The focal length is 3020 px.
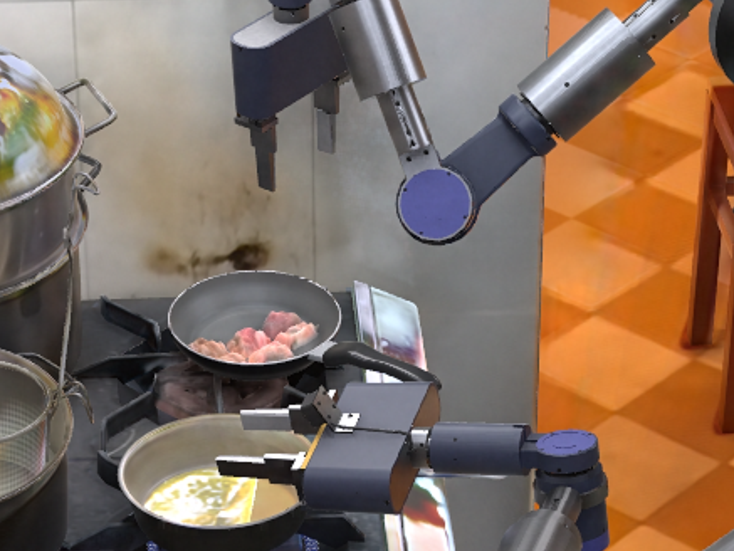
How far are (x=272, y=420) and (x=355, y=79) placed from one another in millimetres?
401

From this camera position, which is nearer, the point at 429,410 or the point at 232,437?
the point at 429,410

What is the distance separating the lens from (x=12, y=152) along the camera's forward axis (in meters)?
2.951

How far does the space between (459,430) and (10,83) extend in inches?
24.46

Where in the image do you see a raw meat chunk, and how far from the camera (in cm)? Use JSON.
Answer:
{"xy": [301, 336], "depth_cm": 320.2}

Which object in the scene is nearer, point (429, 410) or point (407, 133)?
point (429, 410)

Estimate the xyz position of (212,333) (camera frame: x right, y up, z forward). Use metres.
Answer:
(-0.165, -0.062, 3.222)

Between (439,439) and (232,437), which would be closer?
(439,439)

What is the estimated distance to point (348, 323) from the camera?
329.6 cm

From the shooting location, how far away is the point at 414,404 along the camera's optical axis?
2739mm

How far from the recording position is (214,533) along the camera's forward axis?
2.846m

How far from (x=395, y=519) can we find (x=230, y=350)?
31.0 centimetres

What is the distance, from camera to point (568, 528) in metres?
2.570

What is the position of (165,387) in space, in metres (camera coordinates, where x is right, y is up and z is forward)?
(-0.213, -0.118, 3.198)

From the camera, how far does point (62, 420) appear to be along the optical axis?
2892 mm

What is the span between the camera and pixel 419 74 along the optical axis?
118.26 inches

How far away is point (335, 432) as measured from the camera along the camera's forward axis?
2723 mm

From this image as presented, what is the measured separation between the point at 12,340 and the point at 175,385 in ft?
0.768

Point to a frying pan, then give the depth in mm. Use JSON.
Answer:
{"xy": [225, 309], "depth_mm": 3255}
